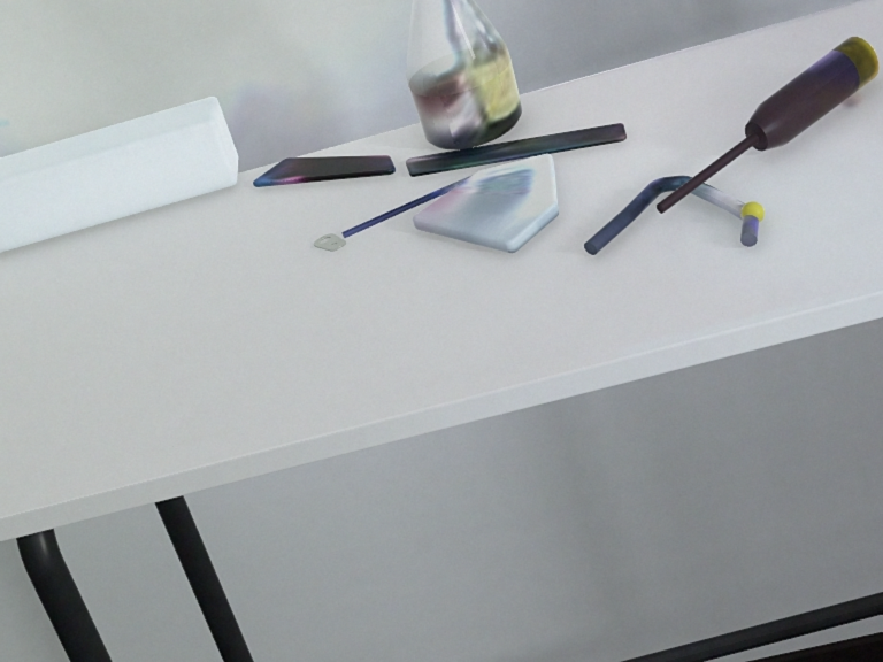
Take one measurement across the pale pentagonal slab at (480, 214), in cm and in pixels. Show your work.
Physical size ~ 8.9 cm
Opposite edges: (420, 230), (557, 196)
Size in the image = sqrt((557 - 420)**2 + (230 - 196)**2) = 141 px
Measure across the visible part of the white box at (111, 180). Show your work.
Physical size ~ 6.6 cm
Opposite edges: (97, 129), (122, 217)
Size in the image = sqrt((122 - 97)**2 + (217 - 129)**2) = 91 px
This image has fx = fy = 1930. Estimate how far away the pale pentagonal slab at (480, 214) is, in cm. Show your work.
Distance from the camera = focal length * physical size / size in the image = 1930 * 8.9 / 141 = 121.8 cm
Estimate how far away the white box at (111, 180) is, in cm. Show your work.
Distance from the camera = focal length * physical size / size in the image = 1930 * 6.6 / 91 = 140.0 cm
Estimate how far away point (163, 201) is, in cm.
134.3
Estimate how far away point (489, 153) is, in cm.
126.9
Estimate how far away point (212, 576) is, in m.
1.480
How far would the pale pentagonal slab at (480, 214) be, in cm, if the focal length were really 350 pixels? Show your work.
Distance from the camera = focal length * physical size / size in the image = 350 * 8.9 / 141 = 22.1 cm
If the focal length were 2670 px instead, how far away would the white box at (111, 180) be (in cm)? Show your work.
Distance from the camera = focal length * physical size / size in the image = 2670 * 6.6 / 91 = 193.6 cm
